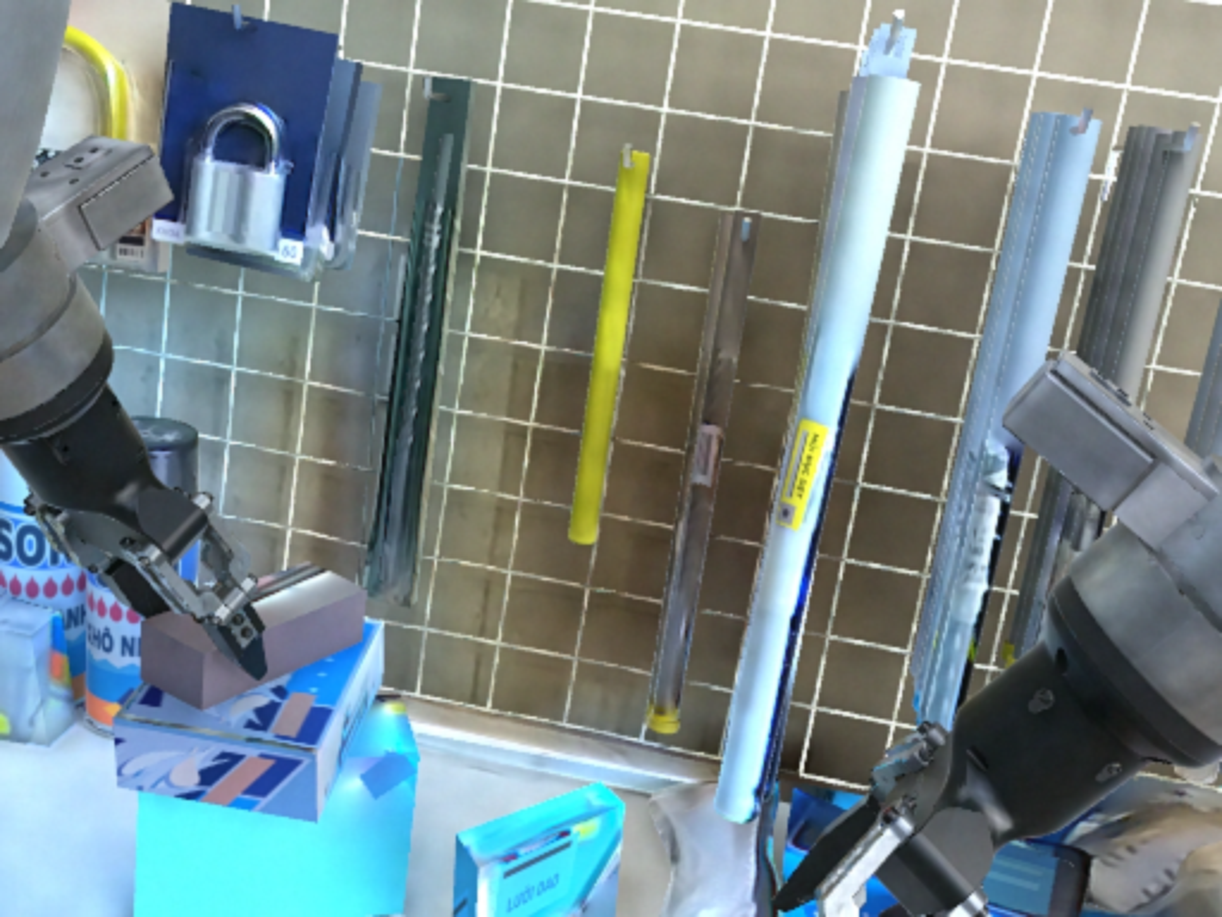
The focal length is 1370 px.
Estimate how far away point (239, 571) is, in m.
0.602
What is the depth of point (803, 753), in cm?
90.2
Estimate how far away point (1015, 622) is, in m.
0.803
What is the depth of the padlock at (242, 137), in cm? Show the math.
True span ≈ 8.4 cm
Edges: (160, 124), (319, 150)
Span in pixels = √((319 - 160)² + (150 - 124)²) = 161 px
Distance from the camera = focal length · true span / span in pixels = 1370 · 8.4 / 161 = 71.5 cm
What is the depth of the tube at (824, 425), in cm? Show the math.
True span ≈ 2.3 cm
Edges: (795, 419), (844, 429)
Span in pixels = √((844 - 795)² + (429 - 419)²) = 50 px
Distance from the camera = focal length · true span / span in pixels = 1370 · 2.3 / 50 = 63.0 cm
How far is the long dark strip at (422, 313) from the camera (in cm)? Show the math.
True span ≈ 33.1 cm
Edges: (388, 604), (450, 79)
Span in pixels = √((450 - 388)² + (604 - 79)²) = 529 px
Distance from the camera = focal length · true span / span in pixels = 1370 · 33.1 / 529 = 85.7 cm
